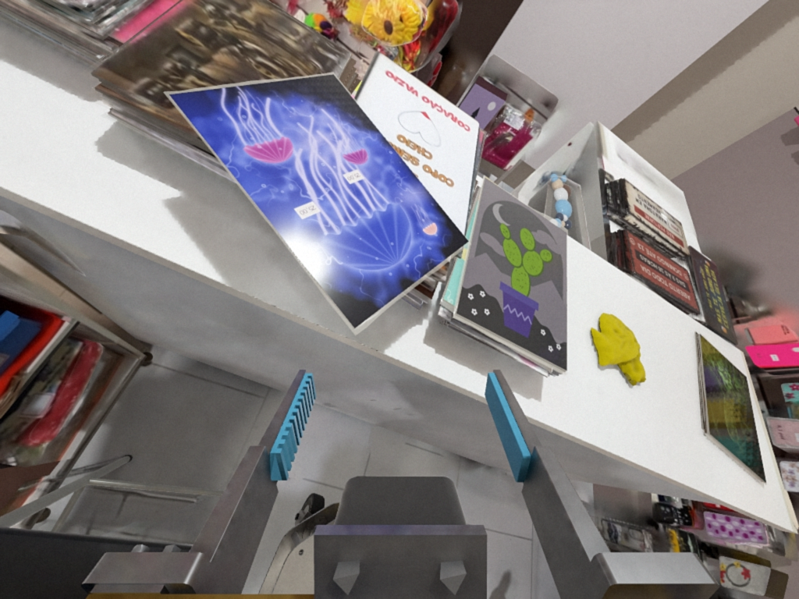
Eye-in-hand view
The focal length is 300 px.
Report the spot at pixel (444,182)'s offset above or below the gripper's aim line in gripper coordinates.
up: 7.8 cm
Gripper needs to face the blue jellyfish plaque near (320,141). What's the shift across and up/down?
left: 9.2 cm, up: 12.6 cm
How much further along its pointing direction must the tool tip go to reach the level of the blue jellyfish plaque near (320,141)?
around 26.7 cm
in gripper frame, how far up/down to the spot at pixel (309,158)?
up: 10.8 cm
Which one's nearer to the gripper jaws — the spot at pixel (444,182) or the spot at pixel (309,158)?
the spot at pixel (309,158)
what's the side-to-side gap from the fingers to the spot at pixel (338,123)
left: 7.6 cm
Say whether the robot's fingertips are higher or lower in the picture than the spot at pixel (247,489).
higher
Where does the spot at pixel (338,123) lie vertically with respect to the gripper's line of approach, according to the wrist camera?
up: 14.8 cm
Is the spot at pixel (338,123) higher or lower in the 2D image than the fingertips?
higher
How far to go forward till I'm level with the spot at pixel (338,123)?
around 30.3 cm
